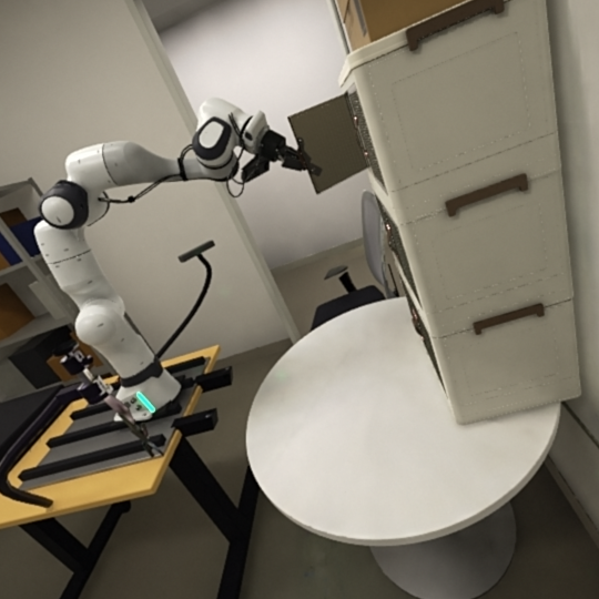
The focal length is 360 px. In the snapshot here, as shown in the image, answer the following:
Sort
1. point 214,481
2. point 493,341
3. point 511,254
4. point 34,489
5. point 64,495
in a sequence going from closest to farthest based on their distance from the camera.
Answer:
point 511,254 < point 493,341 < point 64,495 < point 34,489 < point 214,481

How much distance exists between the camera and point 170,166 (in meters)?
1.002

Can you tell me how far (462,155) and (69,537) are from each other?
215.2 centimetres

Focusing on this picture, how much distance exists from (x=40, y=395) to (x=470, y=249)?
168.7cm

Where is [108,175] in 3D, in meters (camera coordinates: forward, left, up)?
(0.904, 0.480, 0.313)

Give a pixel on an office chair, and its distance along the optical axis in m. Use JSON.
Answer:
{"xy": [371, 239], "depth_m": 1.818}

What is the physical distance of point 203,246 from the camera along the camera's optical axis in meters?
1.552

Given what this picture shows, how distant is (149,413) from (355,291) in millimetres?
1310

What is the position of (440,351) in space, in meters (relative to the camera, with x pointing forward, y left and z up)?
(0.758, -0.306, -0.110)

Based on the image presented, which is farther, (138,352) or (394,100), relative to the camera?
(138,352)

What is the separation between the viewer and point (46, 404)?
1.453 meters

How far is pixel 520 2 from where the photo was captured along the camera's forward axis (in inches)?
18.36

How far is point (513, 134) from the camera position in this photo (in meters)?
0.547

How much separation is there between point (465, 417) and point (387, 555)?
2.737 ft

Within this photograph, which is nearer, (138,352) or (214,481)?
(138,352)

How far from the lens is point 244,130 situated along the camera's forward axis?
90.6 centimetres

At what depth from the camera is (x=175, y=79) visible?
2.040 meters

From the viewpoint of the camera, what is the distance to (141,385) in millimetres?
1143
